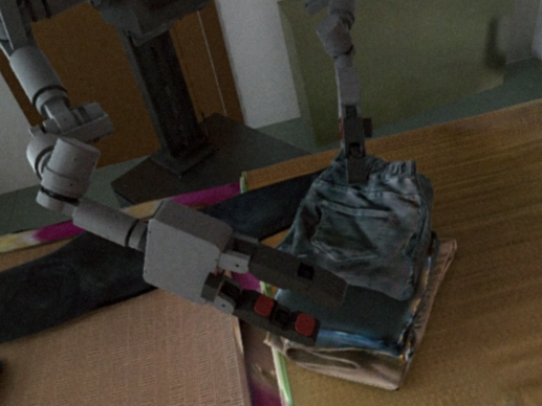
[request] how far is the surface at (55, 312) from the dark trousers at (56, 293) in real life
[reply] 5.3 cm
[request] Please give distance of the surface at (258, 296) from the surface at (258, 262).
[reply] 12.9 cm
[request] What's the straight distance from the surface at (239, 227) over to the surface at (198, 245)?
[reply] 49.0 cm
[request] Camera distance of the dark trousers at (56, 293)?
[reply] 120.2 cm
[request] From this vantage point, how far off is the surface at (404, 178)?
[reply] 106.2 cm
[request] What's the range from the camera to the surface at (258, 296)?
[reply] 86.9 cm
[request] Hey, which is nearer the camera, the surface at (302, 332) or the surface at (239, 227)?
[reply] the surface at (302, 332)
